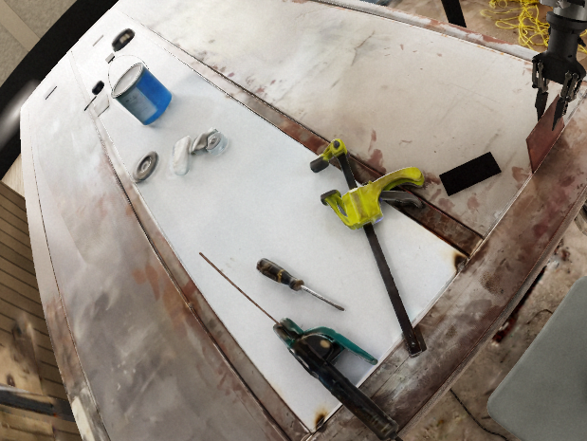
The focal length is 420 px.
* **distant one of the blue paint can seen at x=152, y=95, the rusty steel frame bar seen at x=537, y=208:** The blue paint can
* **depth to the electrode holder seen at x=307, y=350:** 27.5 inches
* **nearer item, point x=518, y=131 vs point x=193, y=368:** Point x=518, y=131
